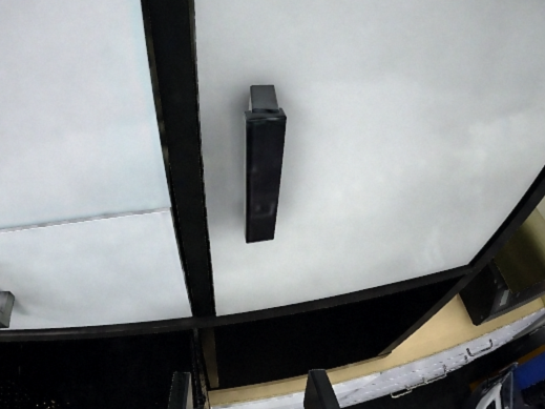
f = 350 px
Pixel (102, 140) sits on which side of the fingers, left or right?
1: left
2: right

1

I want to know the distance between the gripper fingertips and pixel (540, 68).
1: 12.7 centimeters
2: 26.9 centimeters
3: 18.5 centimeters

2

Pixel (407, 146): offset from the fingertips, in the hand frame?
1: 10.6 centimeters to the left, 10.2 centimeters down, 8.2 centimeters forward
2: 10.6 centimeters to the left, 10.2 centimeters up, 8.2 centimeters forward
3: 10.6 centimeters to the right, 10.2 centimeters up, 8.2 centimeters forward
4: 10.6 centimeters to the right, 10.2 centimeters down, 8.2 centimeters forward

3

I need the approach-axis distance from the fingertips to pixel (102, 140).
1: 9.5 centimeters
2: 5.1 centimeters

2

